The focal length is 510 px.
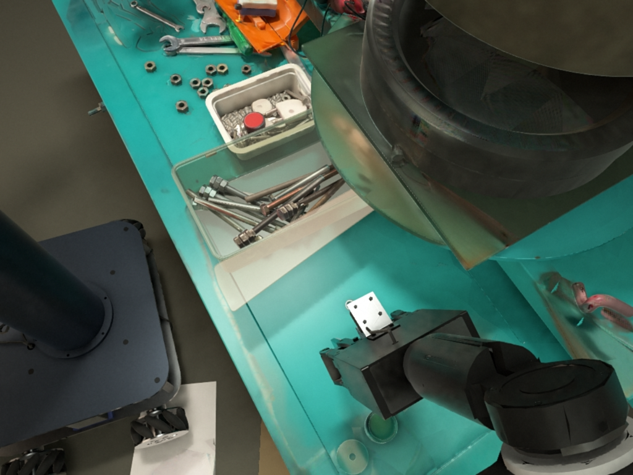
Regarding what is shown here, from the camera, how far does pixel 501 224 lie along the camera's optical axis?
573 mm

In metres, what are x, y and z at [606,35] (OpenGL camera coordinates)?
(0.209, 0.146, -0.367)

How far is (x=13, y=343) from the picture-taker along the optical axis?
3.979 ft

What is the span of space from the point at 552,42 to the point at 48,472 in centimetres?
147.5

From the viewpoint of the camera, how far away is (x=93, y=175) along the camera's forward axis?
172.9 cm

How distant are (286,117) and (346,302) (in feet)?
0.966

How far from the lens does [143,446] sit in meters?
1.304

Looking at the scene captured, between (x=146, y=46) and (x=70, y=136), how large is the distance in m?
1.106

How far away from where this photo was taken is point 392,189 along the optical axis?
1.959ft

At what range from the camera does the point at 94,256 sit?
1312 mm

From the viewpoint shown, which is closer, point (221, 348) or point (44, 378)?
point (44, 378)

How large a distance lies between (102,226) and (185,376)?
18.97 inches

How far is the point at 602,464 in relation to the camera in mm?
200

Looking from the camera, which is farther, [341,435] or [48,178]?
[48,178]

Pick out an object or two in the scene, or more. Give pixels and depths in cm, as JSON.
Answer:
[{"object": "pale washer", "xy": [341, 457], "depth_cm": 59.4}, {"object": "long bolt", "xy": [243, 242], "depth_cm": 67.1}, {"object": "silver open end spanner", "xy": [214, 17], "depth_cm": 87.7}, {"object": "threaded bolt", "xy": [248, 200], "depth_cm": 69.7}]

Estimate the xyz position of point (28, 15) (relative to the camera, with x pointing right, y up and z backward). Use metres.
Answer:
(-1.144, 0.881, -2.026)

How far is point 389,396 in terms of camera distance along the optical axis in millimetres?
360

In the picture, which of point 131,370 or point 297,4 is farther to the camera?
point 131,370
